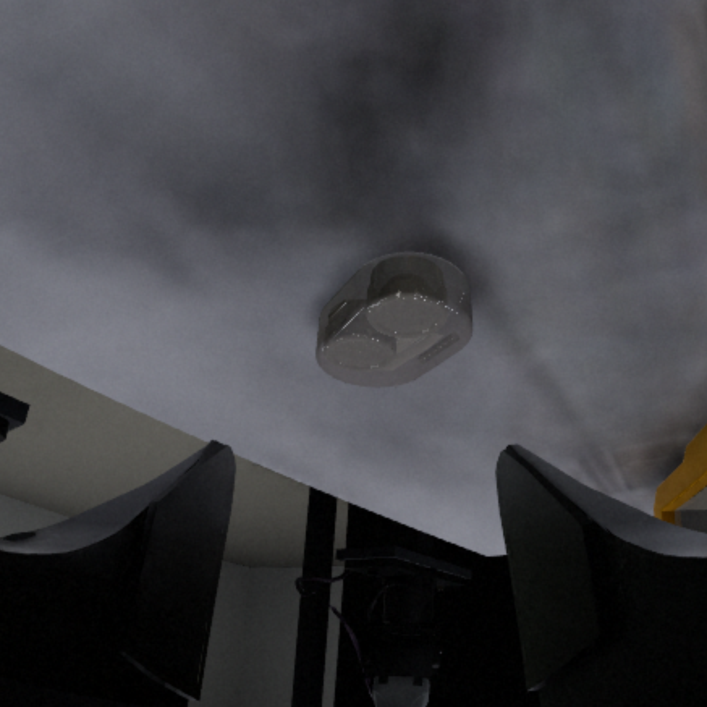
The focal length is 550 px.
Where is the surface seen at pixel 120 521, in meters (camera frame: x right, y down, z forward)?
(-0.040, 0.028, 0.085)

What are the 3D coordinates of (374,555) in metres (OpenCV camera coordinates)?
(0.024, 0.221, 0.575)

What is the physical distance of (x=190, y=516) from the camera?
0.356 ft

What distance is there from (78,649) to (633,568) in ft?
0.268

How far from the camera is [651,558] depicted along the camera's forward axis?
0.065 m

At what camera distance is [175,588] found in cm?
9.8

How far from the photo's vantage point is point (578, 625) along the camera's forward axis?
82 mm

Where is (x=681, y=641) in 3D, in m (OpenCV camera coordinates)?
(0.042, 0.035, 0.055)

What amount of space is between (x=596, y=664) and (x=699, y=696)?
33 millimetres

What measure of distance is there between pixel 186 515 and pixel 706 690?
0.097 metres

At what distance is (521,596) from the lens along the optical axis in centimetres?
11.8

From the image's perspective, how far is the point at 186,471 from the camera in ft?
0.381

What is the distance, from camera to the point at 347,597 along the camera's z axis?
1459 millimetres

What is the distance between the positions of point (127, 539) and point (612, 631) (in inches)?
3.24

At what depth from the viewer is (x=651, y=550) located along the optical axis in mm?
65

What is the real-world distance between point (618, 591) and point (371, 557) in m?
0.537

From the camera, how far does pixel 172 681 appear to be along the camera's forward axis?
0.297 ft
